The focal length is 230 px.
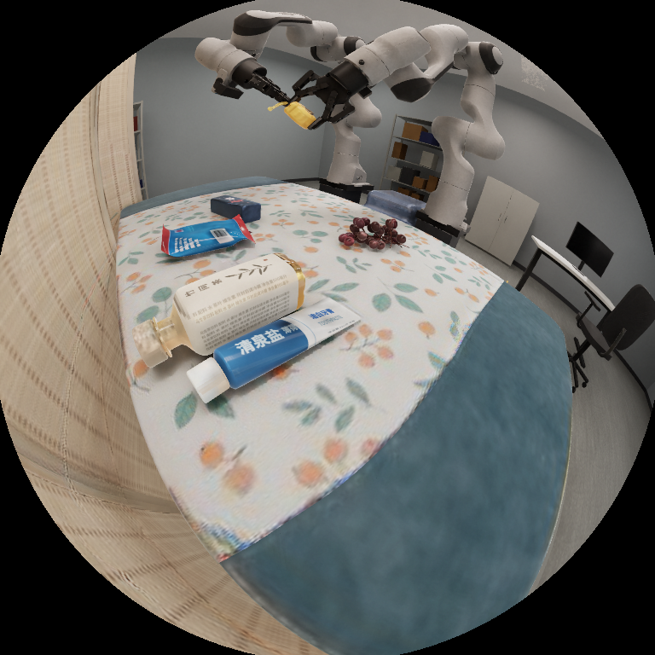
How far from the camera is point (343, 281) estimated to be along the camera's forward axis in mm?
332

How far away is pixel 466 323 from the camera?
29.8 centimetres

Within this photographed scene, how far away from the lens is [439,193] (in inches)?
24.31

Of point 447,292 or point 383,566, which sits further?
point 447,292

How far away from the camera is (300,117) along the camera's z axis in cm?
32.4

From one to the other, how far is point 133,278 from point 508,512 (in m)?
0.567

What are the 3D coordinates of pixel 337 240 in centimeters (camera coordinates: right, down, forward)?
(2.0, -17.3, 43.9)

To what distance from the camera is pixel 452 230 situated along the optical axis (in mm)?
643

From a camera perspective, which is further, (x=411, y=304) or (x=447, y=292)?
(x=447, y=292)

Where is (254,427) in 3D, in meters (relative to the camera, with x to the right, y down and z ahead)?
(-0.058, 0.079, 0.165)

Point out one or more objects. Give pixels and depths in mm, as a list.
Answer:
- yellow tape measure (302, 118): 326 mm
- dark blue box (251, 212): 448 mm

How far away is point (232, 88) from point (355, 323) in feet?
2.060

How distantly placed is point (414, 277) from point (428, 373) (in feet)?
0.690

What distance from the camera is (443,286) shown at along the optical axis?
0.376 metres

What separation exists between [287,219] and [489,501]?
23.78 inches

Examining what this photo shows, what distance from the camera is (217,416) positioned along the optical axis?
0.542 ft

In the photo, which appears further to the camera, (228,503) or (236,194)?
(236,194)

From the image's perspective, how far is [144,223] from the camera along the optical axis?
0.444 meters
